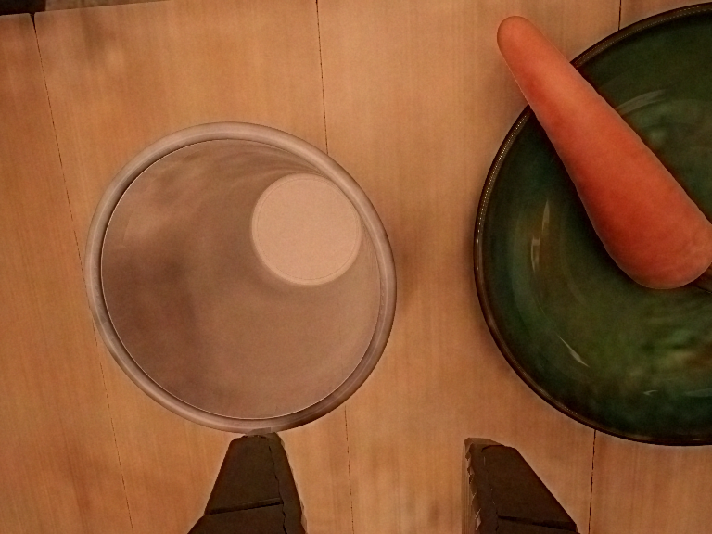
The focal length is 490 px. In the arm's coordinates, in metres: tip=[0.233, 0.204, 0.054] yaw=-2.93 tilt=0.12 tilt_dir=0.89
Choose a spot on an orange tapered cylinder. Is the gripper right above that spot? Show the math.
Orange tapered cylinder: pixel (667, 240)
Where the gripper would land: (387, 316)
Gap right in the image: about 0.119 m
Gap up in the image: about 0.057 m
Image right, in the arm's axes = (cos(yaw), sin(yaw)) = (cos(-2.93), sin(-2.93)) = (-0.978, -0.210)
Image up, in the arm's axes = (-sin(yaw), cos(yaw)) = (0.210, -0.978)
Move = gap right * image right + gap up * image up = 0.119 * (-0.978, -0.210) + 0.057 * (0.210, -0.978) = (-0.104, -0.081) m
New position = tip + move = (0.233, 0.204) + (-0.104, -0.081) = (0.129, 0.123) m
Distance to move = sqrt((-0.104)^2 + (-0.081)^2) = 0.132 m
Lined up (within 0.02 m)? 0.132 >= 0.02, so no
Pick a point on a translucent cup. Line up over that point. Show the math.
Translucent cup: pixel (204, 280)
Where the gripper would land: (387, 316)
Gap right in the image: about -0.081 m
Gap up in the image: about 0.036 m
Image right, in the arm's axes = (cos(yaw), sin(yaw)) = (cos(-2.93), sin(-2.93)) = (-0.978, -0.210)
Image up, in the arm's axes = (-sin(yaw), cos(yaw)) = (0.210, -0.978)
Move = gap right * image right + gap up * image up = -0.081 * (-0.978, -0.210) + 0.036 * (0.210, -0.978) = (0.087, -0.018) m
New position = tip + move = (0.233, 0.204) + (0.087, -0.018) = (0.320, 0.186) m
Distance to move = sqrt(0.087^2 + (-0.018)^2) = 0.089 m
Lined up before moving (within 0.02 m)? 0.089 >= 0.02, so no
